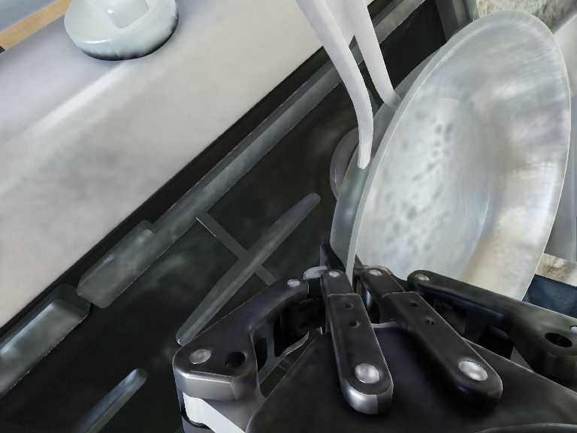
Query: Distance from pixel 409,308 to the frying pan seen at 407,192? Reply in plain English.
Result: Looks like 5.3 in.
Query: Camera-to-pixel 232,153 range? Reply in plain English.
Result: 7.2 in or so.
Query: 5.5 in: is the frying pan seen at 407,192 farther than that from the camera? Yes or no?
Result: Yes
